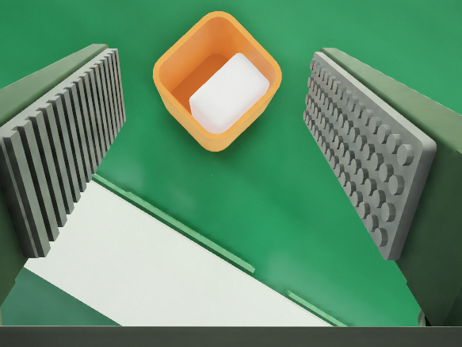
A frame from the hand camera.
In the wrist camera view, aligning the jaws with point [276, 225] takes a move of 2.4 centimetres to the right and 5.8 centimetres down.
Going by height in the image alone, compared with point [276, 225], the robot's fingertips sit higher.
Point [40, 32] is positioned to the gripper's left.
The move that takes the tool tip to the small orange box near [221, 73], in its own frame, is 0.2 centimetres to the right, 0.2 centimetres up and 0.6 centimetres forward.
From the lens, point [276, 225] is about 15.0 centimetres away.
